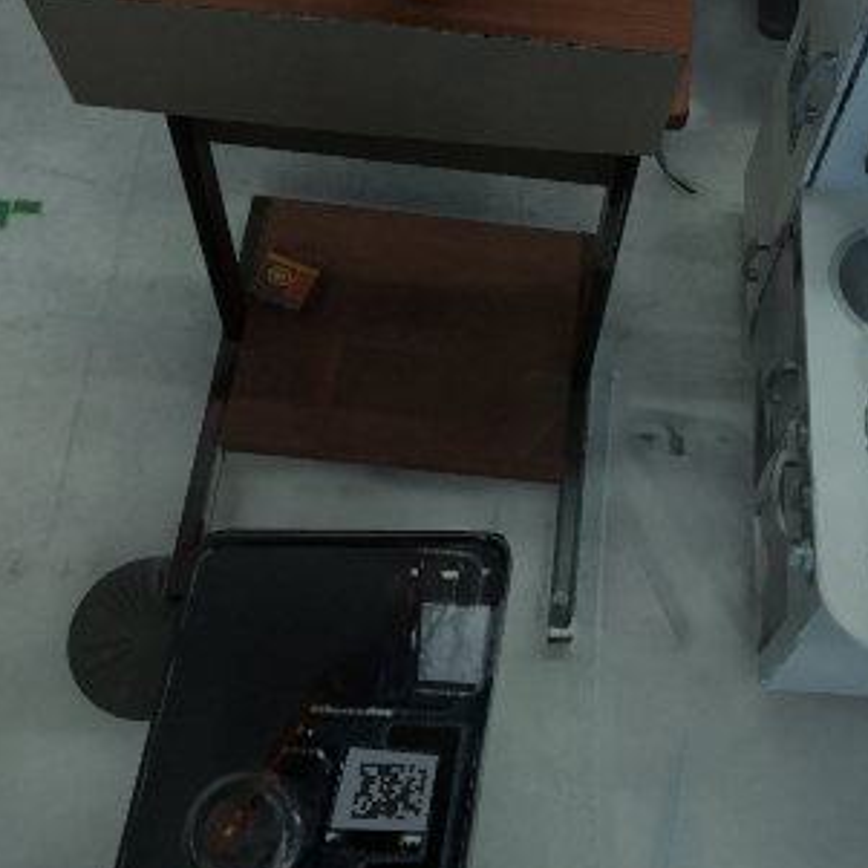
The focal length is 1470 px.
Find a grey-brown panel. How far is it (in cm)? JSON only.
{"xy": [384, 87], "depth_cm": 141.5}
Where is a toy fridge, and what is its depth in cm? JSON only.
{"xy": [840, 18], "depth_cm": 162.3}
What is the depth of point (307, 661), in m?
1.59
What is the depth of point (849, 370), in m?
1.66
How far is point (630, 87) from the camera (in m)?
1.37
